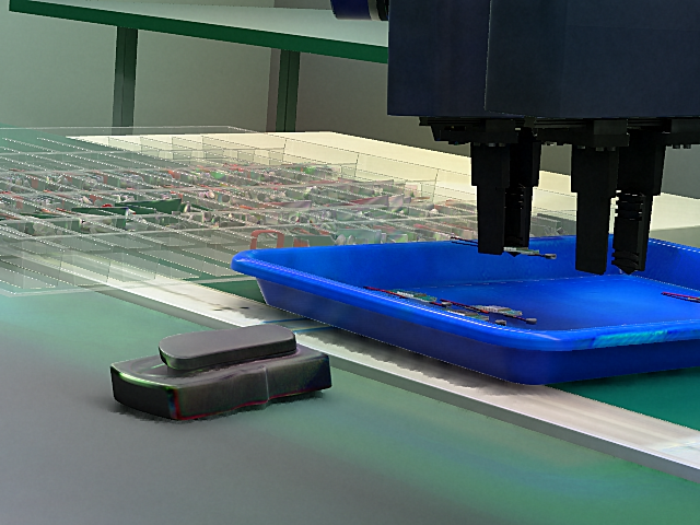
Query: Which is nearer to the camera, would you say: the dark elongated block at column 245, row 357 or the surface at column 60, row 520?
Result: surface at column 60, row 520
Query: In this picture, how far from the camera is the surface at column 217, row 371? Answer in metres.
Result: 0.848
Query: The surface at column 672, row 516 and the surface at column 91, row 370: how much farther off is the second one? Answer in metres.
Result: 0.172
Query: Say the depth of the surface at column 517, row 442. Answer in metres.
Result: 0.833
Query: In this picture, how far from the camera is the surface at column 299, row 368? Answer in metres.
Result: 0.878
Query: Camera distance of the surface at column 444, row 356? Answer in metres.
Result: 0.946
